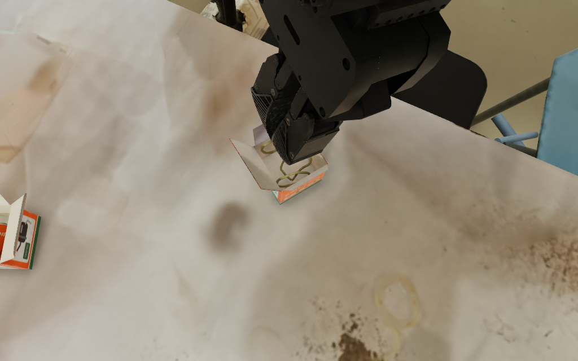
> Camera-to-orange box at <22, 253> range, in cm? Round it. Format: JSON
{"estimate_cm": 36}
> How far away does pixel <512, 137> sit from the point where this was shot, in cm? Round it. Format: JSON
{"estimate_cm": 80}
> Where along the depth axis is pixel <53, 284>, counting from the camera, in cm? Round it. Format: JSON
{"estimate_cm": 38}
